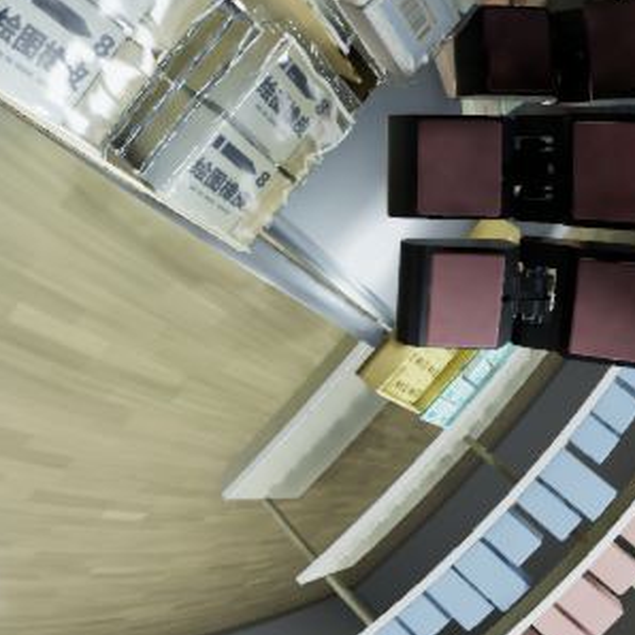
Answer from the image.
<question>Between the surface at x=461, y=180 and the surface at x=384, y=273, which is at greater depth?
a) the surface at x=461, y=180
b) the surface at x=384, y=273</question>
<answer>b</answer>
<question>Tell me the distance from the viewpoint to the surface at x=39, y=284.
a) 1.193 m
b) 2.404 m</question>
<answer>a</answer>
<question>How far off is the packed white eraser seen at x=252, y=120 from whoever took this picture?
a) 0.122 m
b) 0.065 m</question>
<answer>a</answer>
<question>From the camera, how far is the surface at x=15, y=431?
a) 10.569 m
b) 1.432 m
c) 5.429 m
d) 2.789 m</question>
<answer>b</answer>
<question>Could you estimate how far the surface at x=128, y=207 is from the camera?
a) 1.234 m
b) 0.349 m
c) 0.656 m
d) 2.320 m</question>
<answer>a</answer>
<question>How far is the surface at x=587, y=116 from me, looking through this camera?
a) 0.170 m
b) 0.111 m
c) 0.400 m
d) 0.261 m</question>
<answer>b</answer>
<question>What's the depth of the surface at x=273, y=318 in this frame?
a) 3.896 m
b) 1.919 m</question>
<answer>b</answer>
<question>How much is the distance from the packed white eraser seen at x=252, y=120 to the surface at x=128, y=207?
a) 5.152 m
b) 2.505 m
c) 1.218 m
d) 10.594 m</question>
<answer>c</answer>
